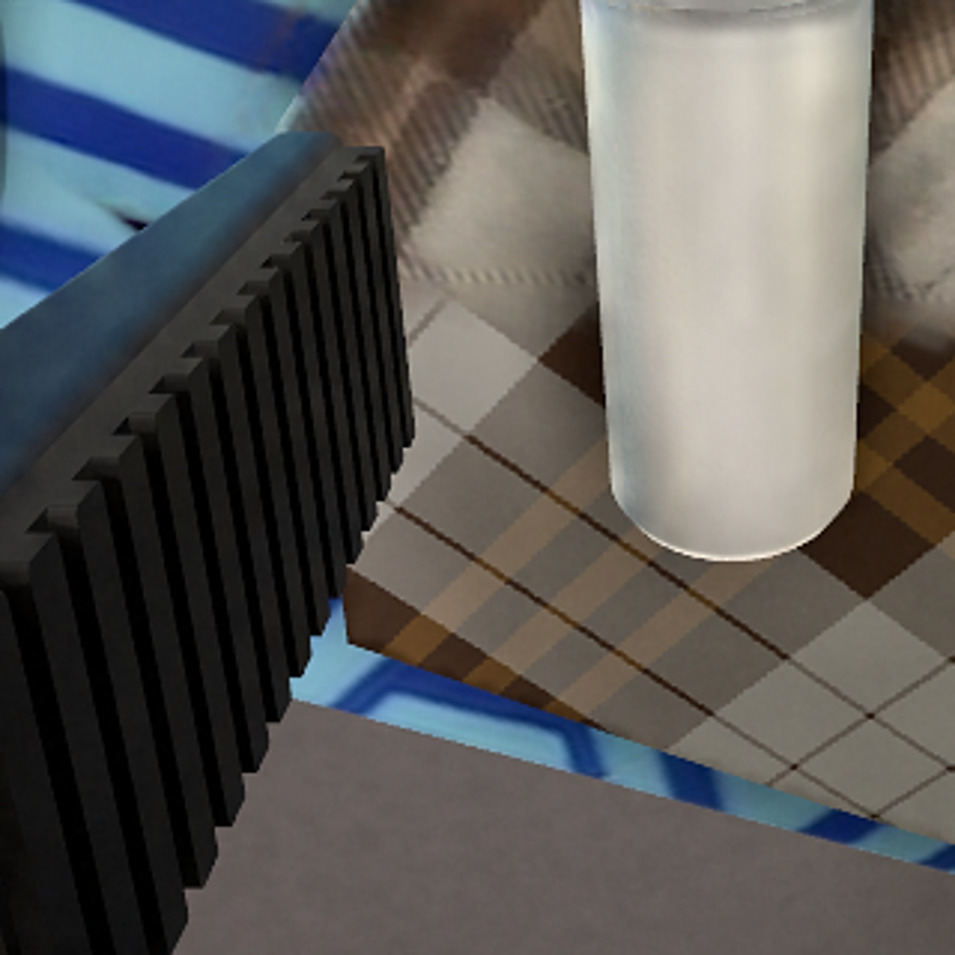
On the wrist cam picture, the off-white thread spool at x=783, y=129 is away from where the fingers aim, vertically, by 2 millimeters up.
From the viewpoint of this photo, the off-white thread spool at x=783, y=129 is 140 millimeters away.
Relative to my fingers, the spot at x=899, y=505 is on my right.
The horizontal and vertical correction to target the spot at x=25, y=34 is 76 millimeters left and 4 millimeters up.
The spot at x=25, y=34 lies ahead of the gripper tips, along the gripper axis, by 66 millimeters.
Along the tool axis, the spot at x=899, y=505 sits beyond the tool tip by 68 millimeters.
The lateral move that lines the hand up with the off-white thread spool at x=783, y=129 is 2 millimeters right.
